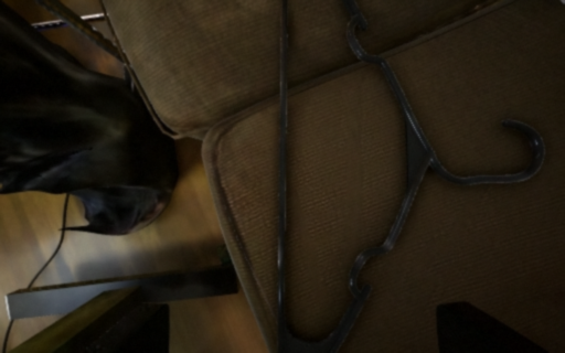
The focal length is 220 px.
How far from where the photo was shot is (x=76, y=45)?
27.36 inches

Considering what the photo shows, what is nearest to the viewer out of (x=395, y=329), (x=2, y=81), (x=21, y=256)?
(x=395, y=329)

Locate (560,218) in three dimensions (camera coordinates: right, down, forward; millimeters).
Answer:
(252, 39, 199)

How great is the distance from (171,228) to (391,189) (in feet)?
2.24

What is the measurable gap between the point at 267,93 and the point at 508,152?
0.23 metres

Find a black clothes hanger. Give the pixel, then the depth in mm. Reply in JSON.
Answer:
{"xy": [416, 143], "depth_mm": 195}

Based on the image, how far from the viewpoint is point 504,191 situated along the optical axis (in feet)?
0.66

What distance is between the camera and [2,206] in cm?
69.6

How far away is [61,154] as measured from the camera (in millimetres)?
383

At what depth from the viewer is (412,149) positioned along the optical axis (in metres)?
0.20

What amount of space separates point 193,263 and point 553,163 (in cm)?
77.5

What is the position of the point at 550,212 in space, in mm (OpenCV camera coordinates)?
(244, 33, 200)

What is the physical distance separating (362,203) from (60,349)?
54.6 centimetres

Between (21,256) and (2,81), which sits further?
(21,256)

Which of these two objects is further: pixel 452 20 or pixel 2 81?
pixel 2 81

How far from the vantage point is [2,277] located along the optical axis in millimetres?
695

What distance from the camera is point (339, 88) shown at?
0.21 meters

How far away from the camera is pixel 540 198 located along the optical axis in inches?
7.90
